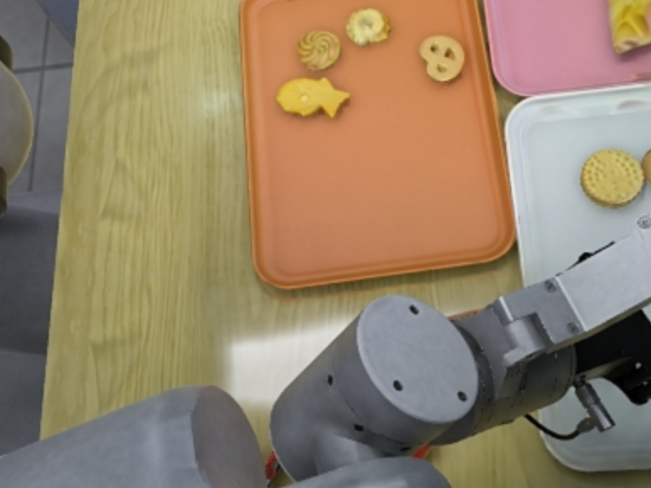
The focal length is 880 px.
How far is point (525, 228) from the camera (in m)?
0.697
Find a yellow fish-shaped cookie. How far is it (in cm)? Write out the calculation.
Pixel: (298, 93)
Edge pixels: (277, 94), (349, 98)
Apparent size = sqrt((349 - 277)^2 + (98 - 94)^2) = 72 px
Physical size: about 6.4 cm
Distance from the camera = focal length * physical size / apparent size = 880 * 6.4 / 72 = 78.2 cm
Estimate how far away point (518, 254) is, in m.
0.684
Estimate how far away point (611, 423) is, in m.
0.454
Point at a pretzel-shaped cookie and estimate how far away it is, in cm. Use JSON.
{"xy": [444, 51], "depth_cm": 76.7}
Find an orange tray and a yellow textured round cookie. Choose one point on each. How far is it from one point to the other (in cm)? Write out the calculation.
Orange tray: pixel (391, 192), depth: about 73.4 cm
Yellow textured round cookie: pixel (613, 172), depth: about 69.8 cm
Offset across the image: about 17.5 cm
Depth offset = 73.4 - 69.8 = 3.6 cm
Distance = sqrt(offset across the image^2 + depth offset^2) = sqrt(17.5^2 + 3.6^2) = 17.9 cm
